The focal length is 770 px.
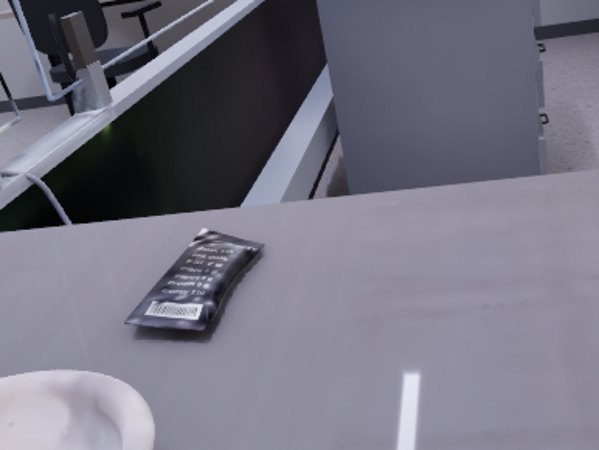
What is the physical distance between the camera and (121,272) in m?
0.58

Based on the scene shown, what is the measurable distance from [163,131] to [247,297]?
1.21m

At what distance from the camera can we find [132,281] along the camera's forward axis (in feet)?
1.85

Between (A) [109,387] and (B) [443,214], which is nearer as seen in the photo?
(A) [109,387]

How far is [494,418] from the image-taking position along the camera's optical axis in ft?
1.15

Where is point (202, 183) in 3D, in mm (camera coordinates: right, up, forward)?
(-229, 96, 1857)

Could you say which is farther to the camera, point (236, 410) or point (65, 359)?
point (65, 359)

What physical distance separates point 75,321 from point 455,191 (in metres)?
0.30

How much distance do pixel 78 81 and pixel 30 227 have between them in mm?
332

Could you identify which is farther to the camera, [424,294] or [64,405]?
[424,294]

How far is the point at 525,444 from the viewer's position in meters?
0.33

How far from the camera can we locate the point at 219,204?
1958mm

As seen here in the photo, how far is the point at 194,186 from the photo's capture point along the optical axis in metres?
1.81

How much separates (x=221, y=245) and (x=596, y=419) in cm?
30.3

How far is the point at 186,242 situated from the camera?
2.001ft

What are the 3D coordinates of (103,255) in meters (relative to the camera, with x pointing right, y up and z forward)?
(-0.155, -0.024, 0.619)

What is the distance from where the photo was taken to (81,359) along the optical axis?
1.557 feet

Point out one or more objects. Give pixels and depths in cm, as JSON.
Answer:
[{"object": "black snack bar wrapper", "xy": [207, 263], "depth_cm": 53.9}]
